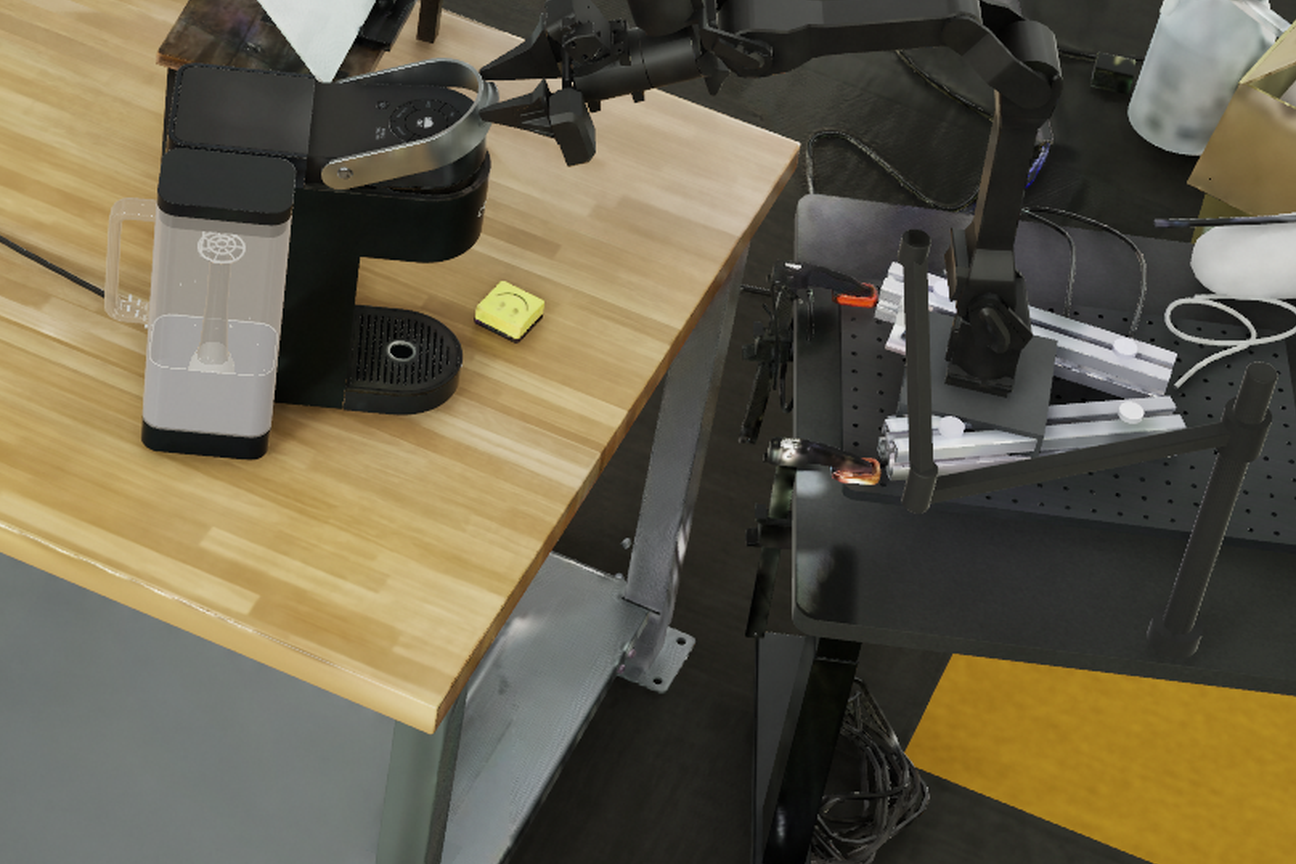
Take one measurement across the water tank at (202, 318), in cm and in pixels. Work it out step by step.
Physical size ≈ 16.2 cm
Opposite edges: (104, 309), (280, 326)
Apparent size = √((280 - 104)² + (326 - 309)²) = 177 px
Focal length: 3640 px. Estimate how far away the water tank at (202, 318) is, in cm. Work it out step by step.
Depth = focal length × physical size / apparent size = 3640 × 16.2 / 177 = 333.2 cm
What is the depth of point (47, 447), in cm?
336.8
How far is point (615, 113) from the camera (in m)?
3.858
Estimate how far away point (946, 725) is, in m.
4.252
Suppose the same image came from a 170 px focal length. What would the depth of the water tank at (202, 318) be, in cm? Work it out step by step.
Depth = focal length × physical size / apparent size = 170 × 16.2 / 177 = 15.6 cm
